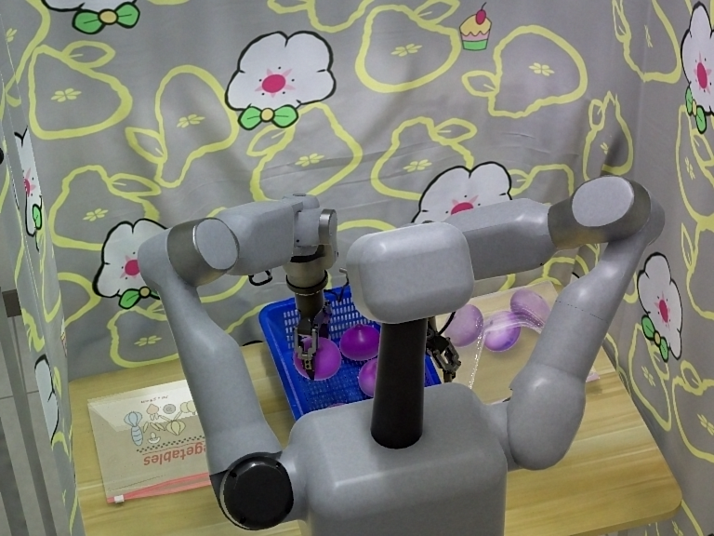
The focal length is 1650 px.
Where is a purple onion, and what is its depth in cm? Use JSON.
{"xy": [368, 342], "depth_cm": 301.1}
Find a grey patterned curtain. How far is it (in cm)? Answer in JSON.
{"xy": [15, 127], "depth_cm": 244.7}
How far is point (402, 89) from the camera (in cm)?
283.6
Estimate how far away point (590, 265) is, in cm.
308.3
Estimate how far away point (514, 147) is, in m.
2.972
